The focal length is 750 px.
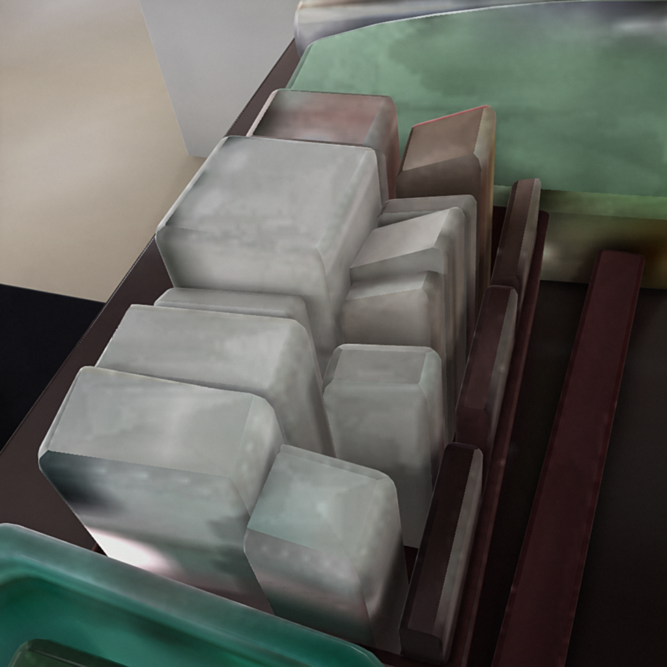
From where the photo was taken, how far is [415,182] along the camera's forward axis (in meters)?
0.204

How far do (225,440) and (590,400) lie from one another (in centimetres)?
11.0

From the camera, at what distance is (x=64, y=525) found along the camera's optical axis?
227mm

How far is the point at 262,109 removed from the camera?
0.222 m

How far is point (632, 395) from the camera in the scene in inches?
9.13

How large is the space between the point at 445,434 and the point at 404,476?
46 millimetres

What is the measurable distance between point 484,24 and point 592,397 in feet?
0.541

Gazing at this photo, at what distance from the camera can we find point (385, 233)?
0.186 metres

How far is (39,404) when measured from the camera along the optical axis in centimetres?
26.1

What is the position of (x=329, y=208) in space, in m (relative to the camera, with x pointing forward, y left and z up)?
(0.173, 0.001, 0.029)

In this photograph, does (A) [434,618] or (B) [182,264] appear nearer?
(A) [434,618]

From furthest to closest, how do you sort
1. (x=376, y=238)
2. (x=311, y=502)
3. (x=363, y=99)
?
(x=363, y=99) → (x=376, y=238) → (x=311, y=502)

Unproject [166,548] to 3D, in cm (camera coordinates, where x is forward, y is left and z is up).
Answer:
(16.4, 3.6, -4.7)

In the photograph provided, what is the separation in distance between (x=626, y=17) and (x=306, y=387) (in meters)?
0.213

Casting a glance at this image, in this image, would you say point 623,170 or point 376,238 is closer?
point 376,238

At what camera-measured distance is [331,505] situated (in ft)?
0.463

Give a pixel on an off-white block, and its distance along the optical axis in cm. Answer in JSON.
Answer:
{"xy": [401, 247], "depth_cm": 17.3}

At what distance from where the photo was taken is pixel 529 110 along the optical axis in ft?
0.881

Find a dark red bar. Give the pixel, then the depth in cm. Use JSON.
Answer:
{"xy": [562, 500], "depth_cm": 18.8}
